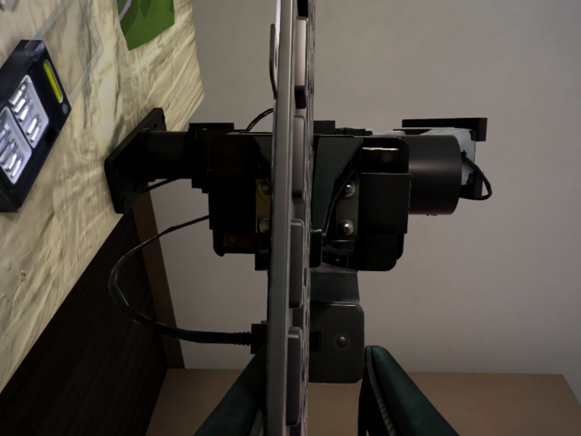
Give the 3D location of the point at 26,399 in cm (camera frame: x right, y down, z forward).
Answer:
(-65.7, 45.3, 115.6)

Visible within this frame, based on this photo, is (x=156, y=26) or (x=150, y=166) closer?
(x=150, y=166)

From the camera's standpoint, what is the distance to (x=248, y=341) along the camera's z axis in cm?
25.2

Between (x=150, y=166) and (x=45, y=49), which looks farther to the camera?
(x=150, y=166)

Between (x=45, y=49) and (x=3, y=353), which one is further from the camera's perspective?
(x=45, y=49)

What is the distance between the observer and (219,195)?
0.770 ft

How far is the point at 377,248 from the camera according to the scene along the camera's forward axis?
23.1 cm

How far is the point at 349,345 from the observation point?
0.237 m

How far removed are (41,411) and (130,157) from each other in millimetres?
995

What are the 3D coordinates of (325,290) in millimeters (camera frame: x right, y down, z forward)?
(21, 42, 268)

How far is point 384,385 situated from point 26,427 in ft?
4.470

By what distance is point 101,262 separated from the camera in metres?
1.558

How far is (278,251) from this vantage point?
0.226ft

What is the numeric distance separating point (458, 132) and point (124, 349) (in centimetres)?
161.8

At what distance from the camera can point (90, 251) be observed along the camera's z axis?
1.572 ft

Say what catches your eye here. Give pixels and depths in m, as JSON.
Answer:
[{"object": "black bit case", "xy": [26, 115], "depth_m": 0.343}, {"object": "black keyboard", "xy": [299, 33], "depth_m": 0.081}]

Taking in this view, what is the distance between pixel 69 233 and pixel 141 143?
174 mm

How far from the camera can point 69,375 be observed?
1356mm
